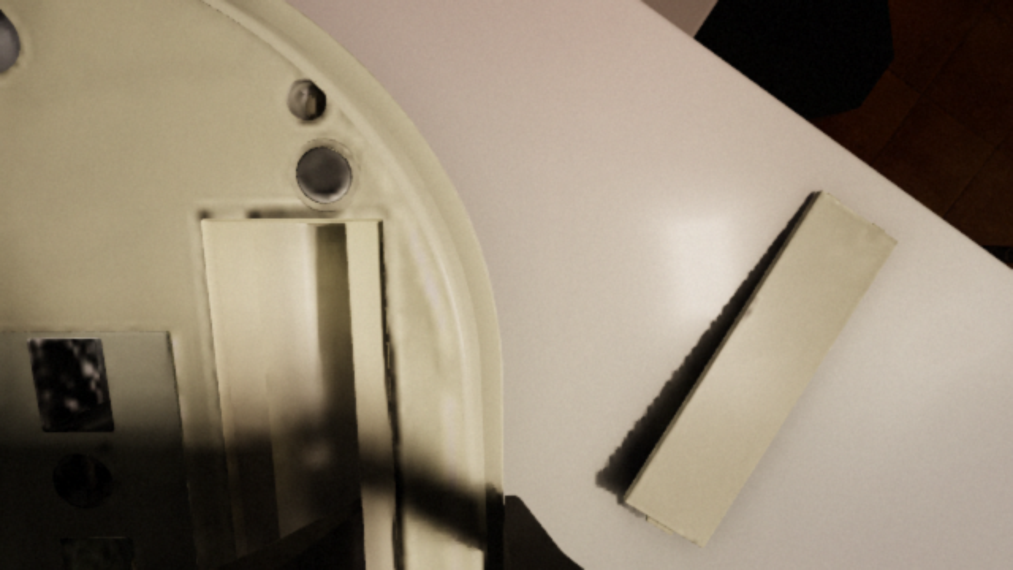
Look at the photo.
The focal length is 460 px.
<question>Grasp planning: width of the battery cover at (842, 243)?
(A) 29 millimetres
(B) 56 millimetres
(C) 15 millimetres
(D) 8 millimetres</question>
<answer>A</answer>
<question>Tell me the distance from the viewpoint to the battery cover at (842, 243).
(A) 63 millimetres
(B) 136 millimetres
(C) 291 millimetres
(D) 624 millimetres</question>
<answer>B</answer>
<question>So how long's the battery cover at (842, 243)?
(A) 197 millimetres
(B) 111 millimetres</question>
<answer>B</answer>
